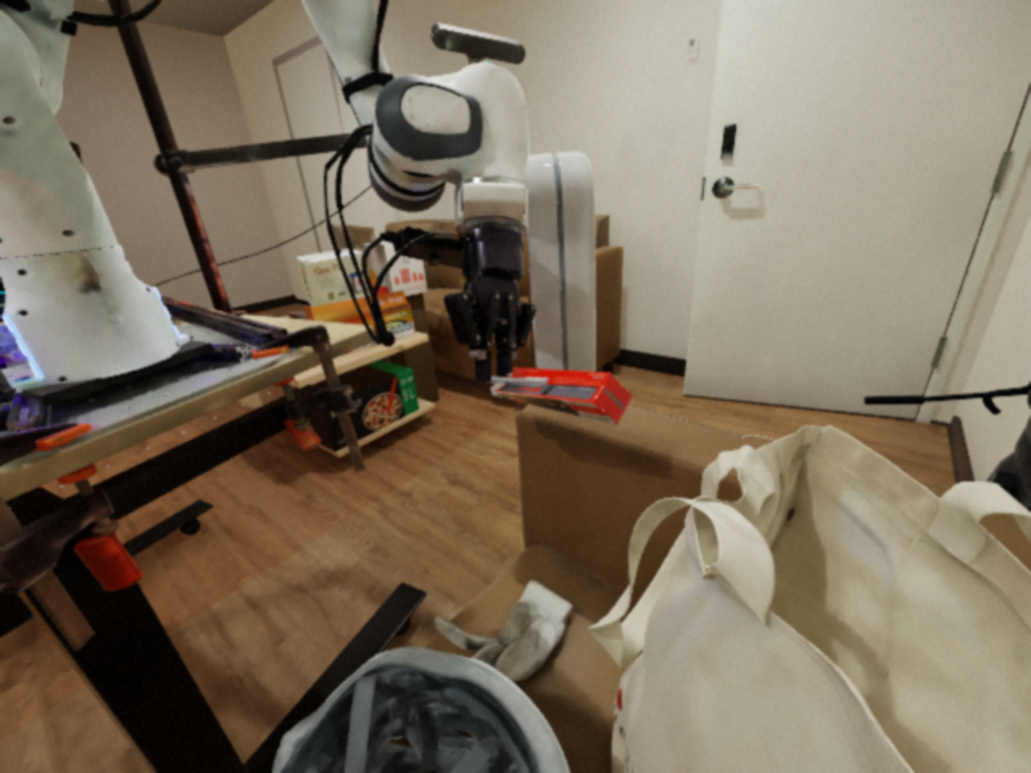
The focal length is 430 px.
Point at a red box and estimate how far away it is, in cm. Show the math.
Position in the image: (596, 392)
Endpoints: (558, 410), (567, 370)
Size in pixels = √((567 − 558)² + (410 − 370)²) = 41 px
True size ≈ 4.3 cm
Depth = focal length × true size / size in pixels = 430 × 4.3 / 41 = 45.1 cm
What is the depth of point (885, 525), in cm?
33.7
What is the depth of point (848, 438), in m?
0.364
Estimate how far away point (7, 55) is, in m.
0.397
